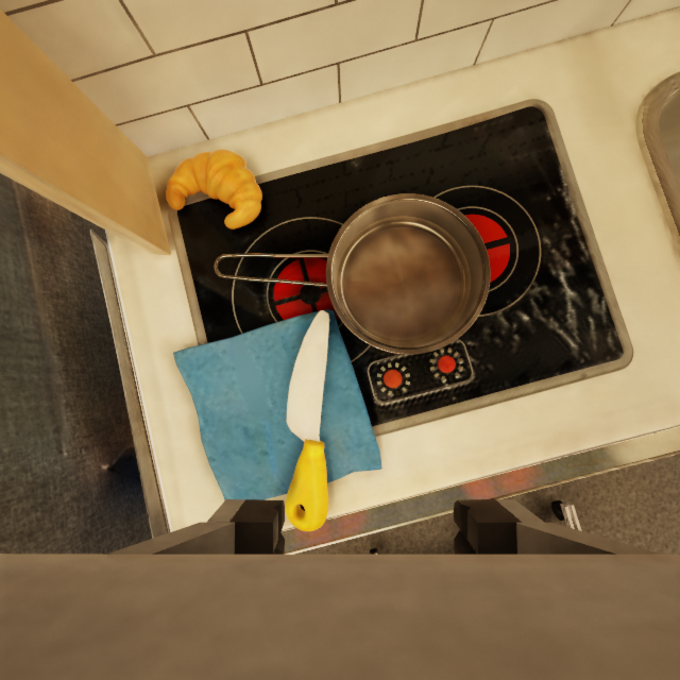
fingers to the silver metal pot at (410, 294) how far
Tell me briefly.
The gap is 178mm.

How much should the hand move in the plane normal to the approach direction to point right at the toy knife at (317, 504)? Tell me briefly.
You'd move 22mm left and 42mm down.

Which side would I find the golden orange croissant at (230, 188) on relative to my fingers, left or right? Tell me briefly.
My answer: left.

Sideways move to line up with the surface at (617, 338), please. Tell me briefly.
Roughly 174mm right for the surface at (617, 338).

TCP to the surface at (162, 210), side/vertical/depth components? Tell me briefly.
135mm left, 153mm up and 161mm forward, gripper frame.

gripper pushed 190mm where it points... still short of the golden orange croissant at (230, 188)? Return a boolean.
False

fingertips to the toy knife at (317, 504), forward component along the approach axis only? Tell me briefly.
Still 135mm.

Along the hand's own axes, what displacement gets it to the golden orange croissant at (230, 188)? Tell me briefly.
Move the gripper 79mm left, 157mm up and 136mm forward.

